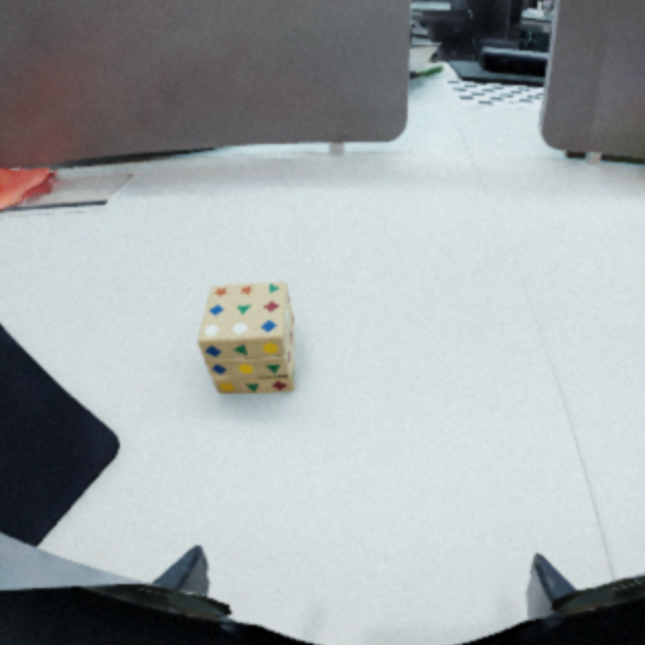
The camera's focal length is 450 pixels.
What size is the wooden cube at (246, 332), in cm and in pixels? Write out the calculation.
Physical size ≈ 7.8 cm
Edge pixels: (246, 283), (246, 392)
Size in pixels = 392 - 283 = 109 px
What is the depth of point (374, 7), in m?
0.510
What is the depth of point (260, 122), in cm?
60.7
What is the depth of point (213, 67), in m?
0.552
